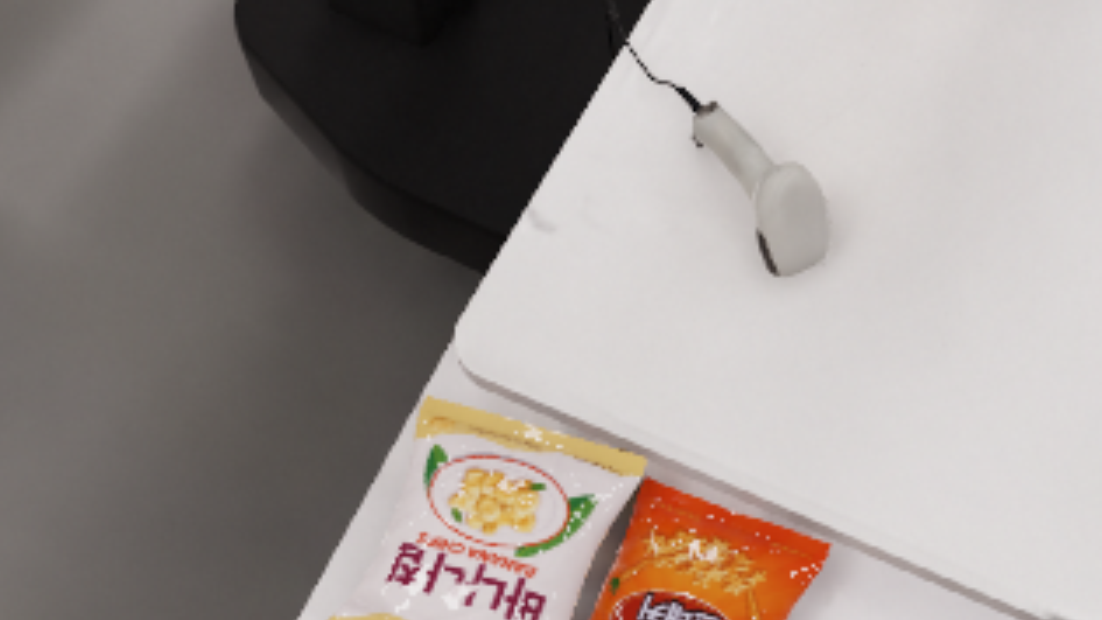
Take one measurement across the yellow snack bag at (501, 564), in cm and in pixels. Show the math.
Actual span ~ 15.6 cm
Edge pixels: (388, 524), (577, 591)
Span in the image = sqrt((577 - 388)**2 + (591 - 524)**2) = 201 px
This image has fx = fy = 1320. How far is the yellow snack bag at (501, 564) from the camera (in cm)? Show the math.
Distance from the camera = focal length * actual span / span in the image = 1320 * 15.6 / 201 = 102.4 cm
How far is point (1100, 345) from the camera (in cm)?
114.3
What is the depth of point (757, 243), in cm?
117.0
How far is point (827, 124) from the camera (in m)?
1.226
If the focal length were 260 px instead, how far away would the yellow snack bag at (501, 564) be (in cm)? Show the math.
Distance from the camera = focal length * actual span / span in the image = 260 * 15.6 / 201 = 20.2 cm
